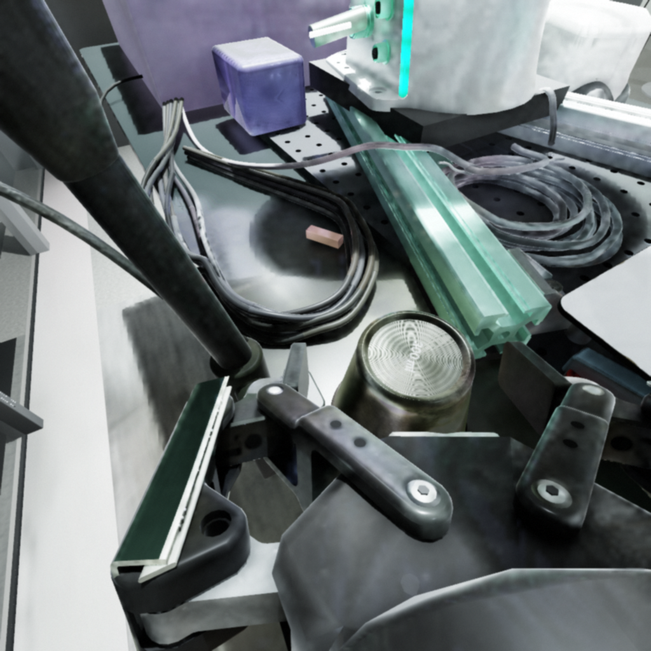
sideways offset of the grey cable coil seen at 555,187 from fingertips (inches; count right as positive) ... 6.1
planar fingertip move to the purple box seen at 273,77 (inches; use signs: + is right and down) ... -3.8, -6.8
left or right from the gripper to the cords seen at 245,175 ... left
